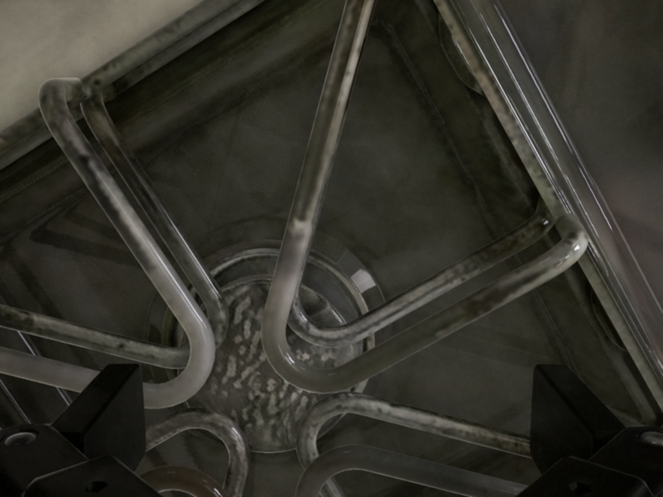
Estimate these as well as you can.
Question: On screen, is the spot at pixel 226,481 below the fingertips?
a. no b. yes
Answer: b

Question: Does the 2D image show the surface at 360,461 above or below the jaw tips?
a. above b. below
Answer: b

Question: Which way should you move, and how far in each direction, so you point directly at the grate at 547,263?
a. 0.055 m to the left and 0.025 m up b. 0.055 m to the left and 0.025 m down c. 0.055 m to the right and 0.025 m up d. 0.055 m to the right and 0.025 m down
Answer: c

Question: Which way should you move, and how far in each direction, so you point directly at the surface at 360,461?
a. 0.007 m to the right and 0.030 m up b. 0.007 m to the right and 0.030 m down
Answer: b

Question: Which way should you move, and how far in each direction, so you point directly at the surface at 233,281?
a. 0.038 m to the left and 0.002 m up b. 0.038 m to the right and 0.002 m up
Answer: a

